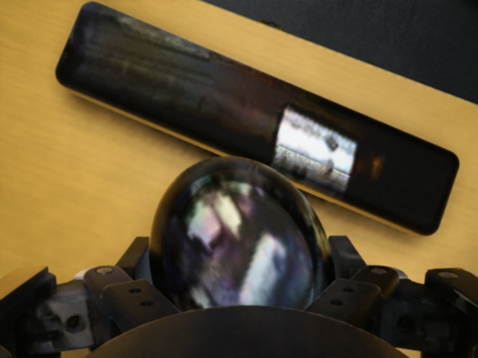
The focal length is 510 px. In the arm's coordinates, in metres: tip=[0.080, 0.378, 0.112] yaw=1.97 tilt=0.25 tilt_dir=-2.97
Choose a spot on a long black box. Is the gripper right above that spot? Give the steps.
Long black box: pixel (161, 93)
Spot straight below the gripper: (233, 248)
Error right in the image ≈ -0.034 m
Error up in the image ≈ 0.074 m
Image right, in the arm's axes = (cos(yaw), sin(yaw)) = (cos(1.97), sin(1.97)) = (-0.389, 0.921)
Image up, in the arm's axes = (-sin(yaw), cos(yaw)) = (-0.921, -0.389)
Move = error right × image right + error up × image up = -0.034 × (-0.389, 0.921) + 0.074 × (-0.921, -0.389) = (-0.055, -0.060) m
Target = tip + move = (0.080, 0.378) + (-0.055, -0.060) = (0.025, 0.318) m
Distance to move = √((-0.055)² + (-0.060)²) = 0.081 m
Lined up (within 0.02 m)? 0.081 ≥ 0.02, so no
